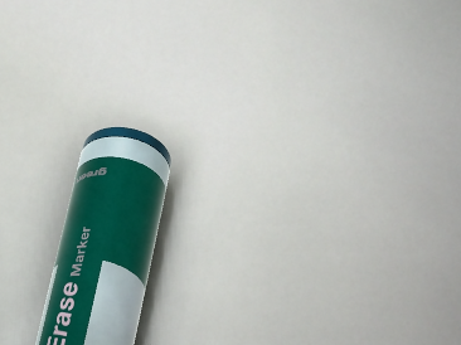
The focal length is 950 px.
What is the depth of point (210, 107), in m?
0.228
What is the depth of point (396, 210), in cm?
20.9
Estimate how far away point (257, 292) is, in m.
0.196
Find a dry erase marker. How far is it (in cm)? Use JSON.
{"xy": [120, 179], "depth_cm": 19.0}
